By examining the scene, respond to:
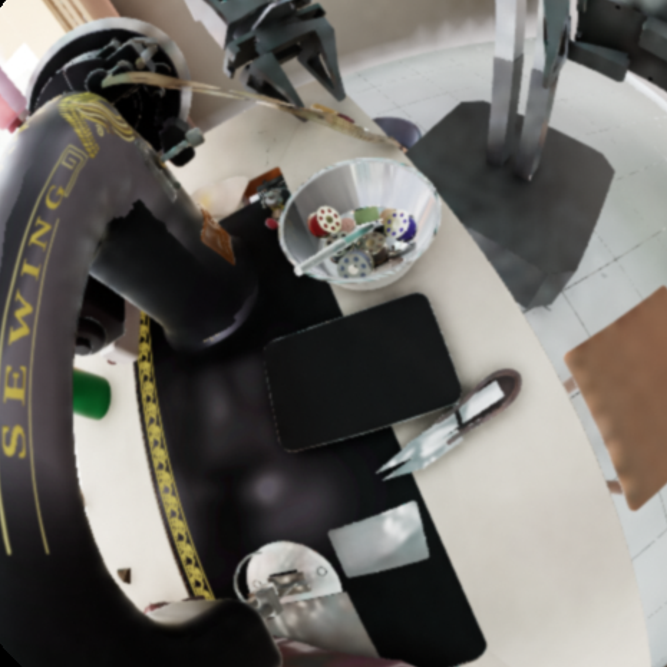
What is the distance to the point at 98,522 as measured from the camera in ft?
0.672

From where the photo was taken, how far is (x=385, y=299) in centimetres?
20.3

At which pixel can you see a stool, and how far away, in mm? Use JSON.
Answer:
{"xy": [651, 390], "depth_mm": 343}

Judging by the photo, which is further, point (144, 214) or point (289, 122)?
point (289, 122)

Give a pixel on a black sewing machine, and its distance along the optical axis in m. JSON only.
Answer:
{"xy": [188, 306], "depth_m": 0.201}

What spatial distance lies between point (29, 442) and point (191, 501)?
165mm

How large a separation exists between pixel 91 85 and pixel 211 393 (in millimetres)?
212

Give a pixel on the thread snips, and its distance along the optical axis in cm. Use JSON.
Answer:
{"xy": [508, 382], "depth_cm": 16.2}

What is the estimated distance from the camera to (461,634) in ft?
0.392

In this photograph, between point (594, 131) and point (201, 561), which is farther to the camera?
point (594, 131)

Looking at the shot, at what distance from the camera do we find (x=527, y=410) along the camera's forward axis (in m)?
0.157

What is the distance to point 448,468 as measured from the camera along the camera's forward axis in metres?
0.160

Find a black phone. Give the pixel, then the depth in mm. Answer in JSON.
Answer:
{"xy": [333, 395], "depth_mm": 182}

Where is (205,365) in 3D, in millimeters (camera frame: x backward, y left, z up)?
(-222, 91, -23)

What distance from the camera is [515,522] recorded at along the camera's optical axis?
138mm

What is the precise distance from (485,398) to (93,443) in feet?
1.038

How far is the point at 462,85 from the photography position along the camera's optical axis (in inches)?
52.17

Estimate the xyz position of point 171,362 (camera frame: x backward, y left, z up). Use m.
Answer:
(-0.232, 0.126, -0.023)

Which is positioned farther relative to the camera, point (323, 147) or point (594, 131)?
point (594, 131)

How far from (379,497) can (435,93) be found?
6.105ft

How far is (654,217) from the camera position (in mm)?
815
